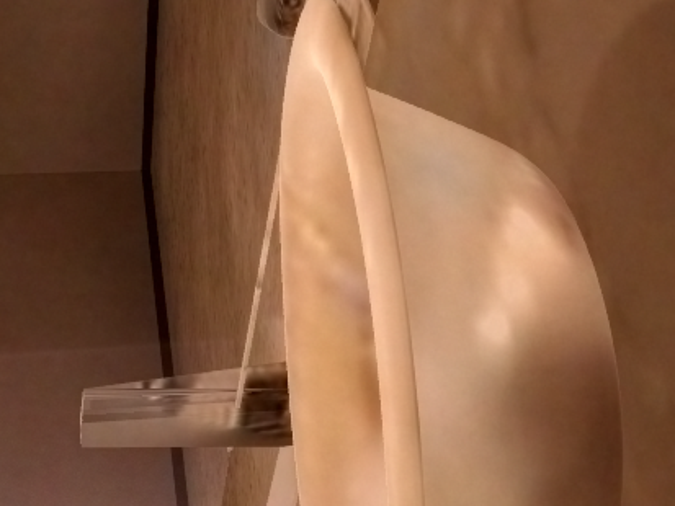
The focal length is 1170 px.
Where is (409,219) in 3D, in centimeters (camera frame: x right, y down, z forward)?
(1.1, -0.5, 17.2)

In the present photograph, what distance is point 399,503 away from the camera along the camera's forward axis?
0.15m

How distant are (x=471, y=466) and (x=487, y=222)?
0.125ft

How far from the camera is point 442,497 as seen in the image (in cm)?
16.2

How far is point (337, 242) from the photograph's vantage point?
0.27m

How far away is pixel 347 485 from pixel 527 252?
10.8cm

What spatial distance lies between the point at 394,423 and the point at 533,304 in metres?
0.04

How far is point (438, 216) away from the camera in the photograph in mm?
175

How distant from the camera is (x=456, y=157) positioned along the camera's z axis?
0.19 metres

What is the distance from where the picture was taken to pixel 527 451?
0.17 m

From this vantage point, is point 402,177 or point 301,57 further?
point 301,57

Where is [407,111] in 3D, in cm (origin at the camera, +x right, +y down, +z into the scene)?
(1.2, -2.4, 19.8)

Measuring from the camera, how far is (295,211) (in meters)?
0.27

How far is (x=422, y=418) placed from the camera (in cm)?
16.1

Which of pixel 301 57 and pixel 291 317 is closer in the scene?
pixel 301 57

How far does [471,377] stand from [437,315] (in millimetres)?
10

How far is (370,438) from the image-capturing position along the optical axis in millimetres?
272

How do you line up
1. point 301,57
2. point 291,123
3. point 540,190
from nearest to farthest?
point 540,190 < point 301,57 < point 291,123

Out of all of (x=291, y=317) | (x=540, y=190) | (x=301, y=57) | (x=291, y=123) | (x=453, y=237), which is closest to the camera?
(x=453, y=237)

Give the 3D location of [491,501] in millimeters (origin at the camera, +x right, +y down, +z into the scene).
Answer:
(22, 35, 167)

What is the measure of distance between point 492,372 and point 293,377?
0.389 ft

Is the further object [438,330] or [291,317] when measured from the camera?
[291,317]
